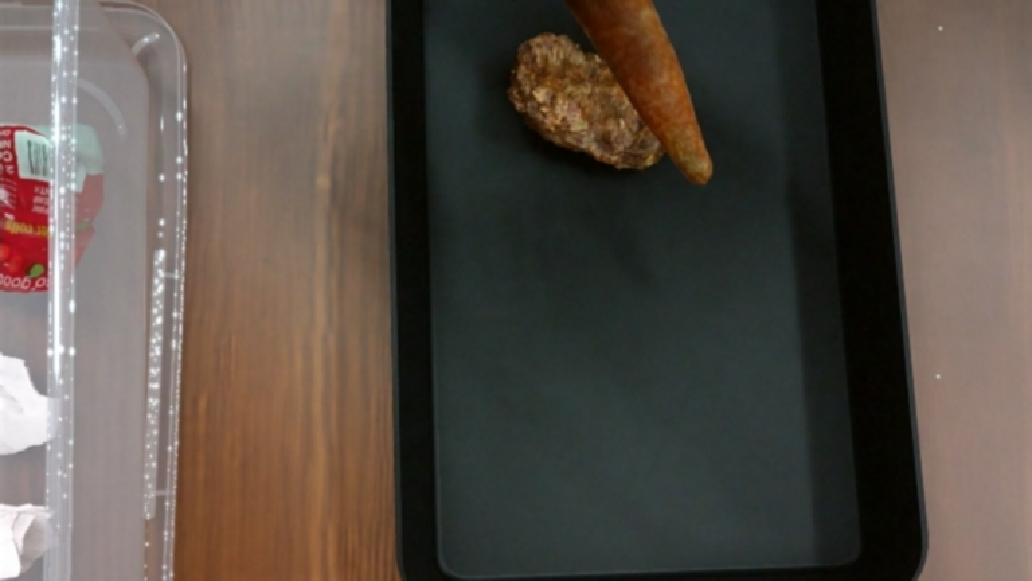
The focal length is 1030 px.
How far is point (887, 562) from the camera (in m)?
0.379
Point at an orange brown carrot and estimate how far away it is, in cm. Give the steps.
Location: (648, 59)
Endpoints: (627, 96), (678, 63)
Apparent size = √((678 − 627)² + (96 − 63)²) = 61 px
True size ≈ 1.7 cm
Depth = focal length × true size / apparent size = 1030 × 1.7 / 61 = 28.7 cm
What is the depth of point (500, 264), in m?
0.420
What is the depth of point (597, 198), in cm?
42.4
